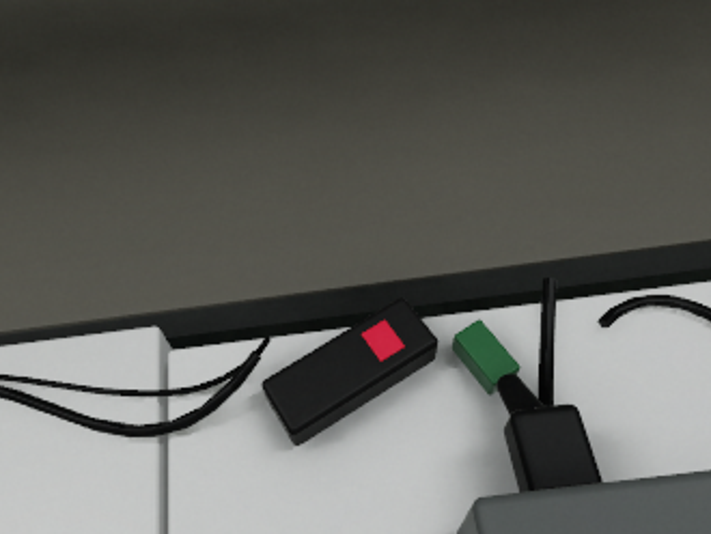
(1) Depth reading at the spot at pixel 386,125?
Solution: 31.4 cm
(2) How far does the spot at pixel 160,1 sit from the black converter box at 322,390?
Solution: 23.4 cm
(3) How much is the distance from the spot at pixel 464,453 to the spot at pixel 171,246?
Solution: 13.7 cm
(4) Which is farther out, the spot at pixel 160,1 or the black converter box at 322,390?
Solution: The spot at pixel 160,1
